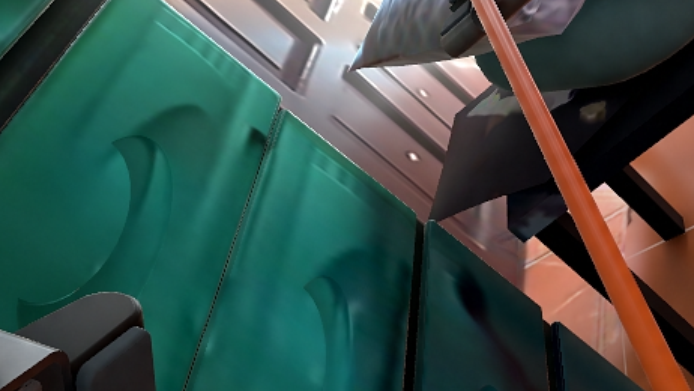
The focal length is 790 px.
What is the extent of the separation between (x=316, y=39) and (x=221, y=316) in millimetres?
912

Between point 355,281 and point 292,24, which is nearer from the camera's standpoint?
point 355,281

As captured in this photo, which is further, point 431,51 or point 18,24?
point 431,51

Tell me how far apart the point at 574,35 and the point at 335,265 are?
339mm

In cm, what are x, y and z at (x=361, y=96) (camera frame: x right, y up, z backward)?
(2.6, 17.9, -143.2)

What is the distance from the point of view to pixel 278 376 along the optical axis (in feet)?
1.949

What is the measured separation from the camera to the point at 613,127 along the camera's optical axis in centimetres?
88.1

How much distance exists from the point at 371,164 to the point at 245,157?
65.1 cm

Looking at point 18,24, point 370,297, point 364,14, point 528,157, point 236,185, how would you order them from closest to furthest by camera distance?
point 18,24 → point 236,185 → point 370,297 → point 528,157 → point 364,14

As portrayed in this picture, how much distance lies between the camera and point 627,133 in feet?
2.803

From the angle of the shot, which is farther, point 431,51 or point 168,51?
point 431,51

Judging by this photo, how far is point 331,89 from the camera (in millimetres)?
1377

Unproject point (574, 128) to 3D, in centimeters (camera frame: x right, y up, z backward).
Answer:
(25.3, 7.4, -87.6)

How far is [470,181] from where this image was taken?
3.229 ft

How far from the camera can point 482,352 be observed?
81.1 centimetres

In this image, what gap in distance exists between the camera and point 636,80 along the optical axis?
851 mm

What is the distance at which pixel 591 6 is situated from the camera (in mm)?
782

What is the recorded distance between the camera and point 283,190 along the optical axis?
727 millimetres

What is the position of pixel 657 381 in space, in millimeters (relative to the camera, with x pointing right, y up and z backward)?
(71, -43, -180)

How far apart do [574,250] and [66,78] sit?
0.607 metres

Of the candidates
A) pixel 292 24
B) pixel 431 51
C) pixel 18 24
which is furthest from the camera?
pixel 292 24

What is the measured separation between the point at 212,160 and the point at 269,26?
708 mm

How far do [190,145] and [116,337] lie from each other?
1.755 ft
